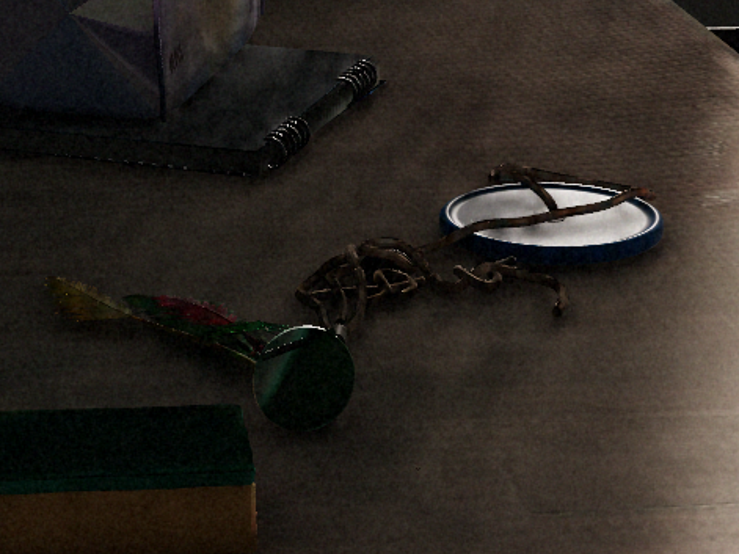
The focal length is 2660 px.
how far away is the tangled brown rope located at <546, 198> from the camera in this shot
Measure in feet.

approximately 4.2 ft

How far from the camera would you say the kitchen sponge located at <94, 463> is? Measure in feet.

approximately 3.0 ft

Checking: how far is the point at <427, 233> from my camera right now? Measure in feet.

approximately 4.1 ft

